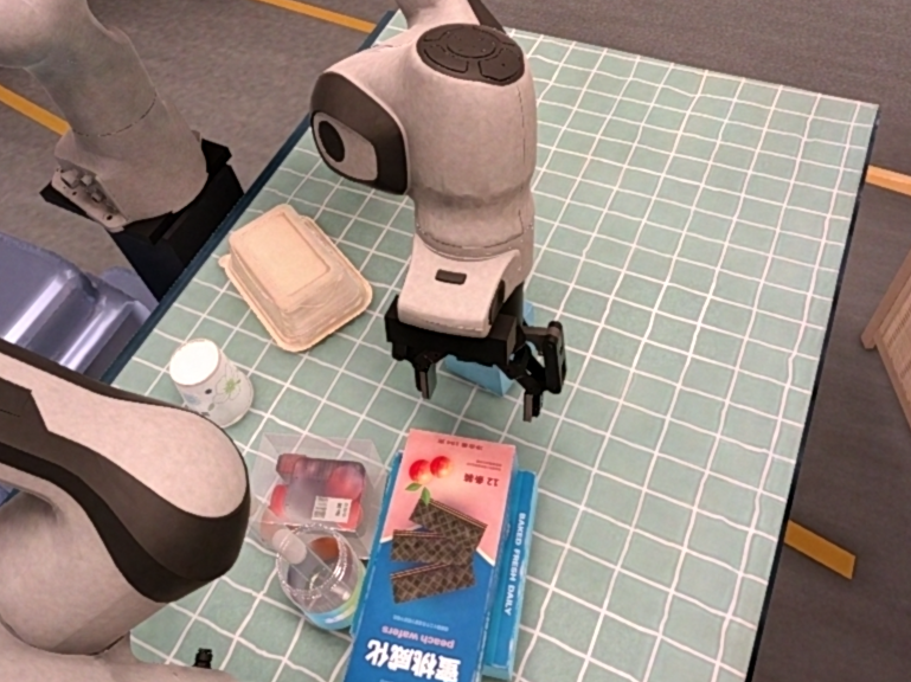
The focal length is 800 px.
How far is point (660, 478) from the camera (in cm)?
75.6
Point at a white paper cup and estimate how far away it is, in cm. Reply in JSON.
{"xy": [196, 371], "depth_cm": 80.5}
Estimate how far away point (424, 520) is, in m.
0.662
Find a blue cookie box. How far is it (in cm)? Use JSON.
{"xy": [517, 544], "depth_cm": 68.7}
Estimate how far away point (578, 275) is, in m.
0.912
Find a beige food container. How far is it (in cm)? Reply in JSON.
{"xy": [297, 295], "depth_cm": 87.4}
